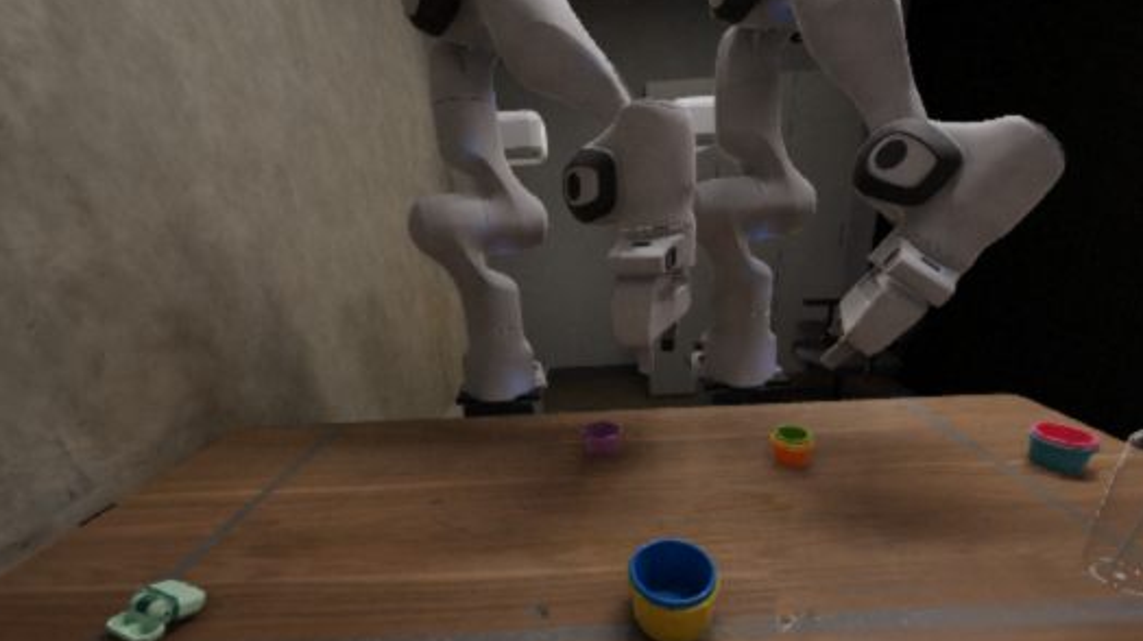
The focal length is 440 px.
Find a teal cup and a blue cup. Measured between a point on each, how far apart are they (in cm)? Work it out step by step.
Teal cup: pixel (1069, 458), depth ≈ 56.2 cm
Blue cup: pixel (686, 565), depth ≈ 42.6 cm
Offset across the image ≈ 52.0 cm
Depth offset = 56.2 - 42.6 = 13.6 cm
Straight-line distance = √(offset across the image² + depth offset²) = √(52.0² + 13.6²) = 53.7 cm
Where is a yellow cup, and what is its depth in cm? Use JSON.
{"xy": [696, 620], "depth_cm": 37.0}
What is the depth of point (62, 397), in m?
0.58
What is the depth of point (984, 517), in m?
0.50
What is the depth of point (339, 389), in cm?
118.8
